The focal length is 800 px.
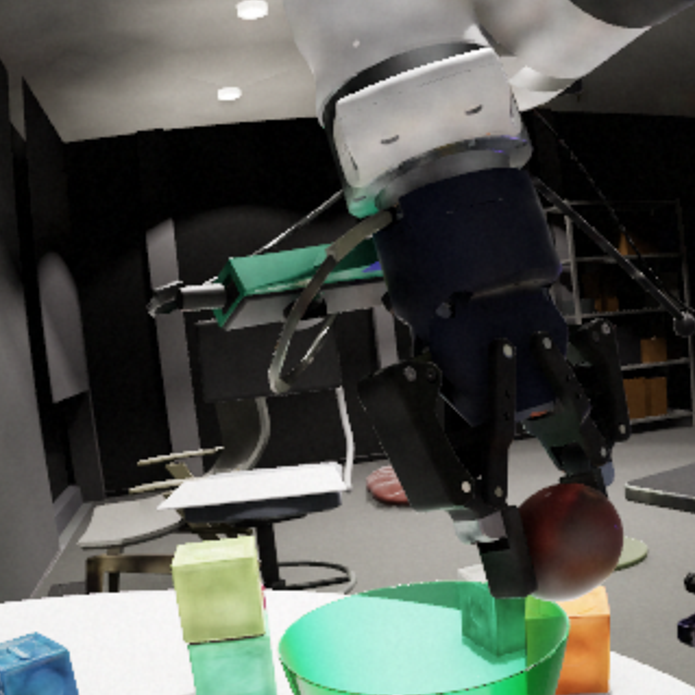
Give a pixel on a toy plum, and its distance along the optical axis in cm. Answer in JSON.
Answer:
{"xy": [567, 532], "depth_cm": 30.0}

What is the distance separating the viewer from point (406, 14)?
1.050 ft

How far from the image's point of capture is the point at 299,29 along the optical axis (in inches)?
13.65

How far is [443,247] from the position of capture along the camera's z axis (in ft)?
1.020

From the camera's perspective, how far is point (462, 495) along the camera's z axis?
11.41 inches

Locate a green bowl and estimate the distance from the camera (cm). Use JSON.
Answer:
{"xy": [445, 661], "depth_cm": 45.0}

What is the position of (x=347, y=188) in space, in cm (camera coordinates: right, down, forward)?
(0.0, -6.9, 34.1)

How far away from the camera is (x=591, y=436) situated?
0.341m

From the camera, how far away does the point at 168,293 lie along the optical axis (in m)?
0.351

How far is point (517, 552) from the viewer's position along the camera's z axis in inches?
11.88

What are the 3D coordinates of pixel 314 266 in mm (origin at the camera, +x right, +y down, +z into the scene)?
(-15, -37, 365)

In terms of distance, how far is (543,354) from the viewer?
33.1cm
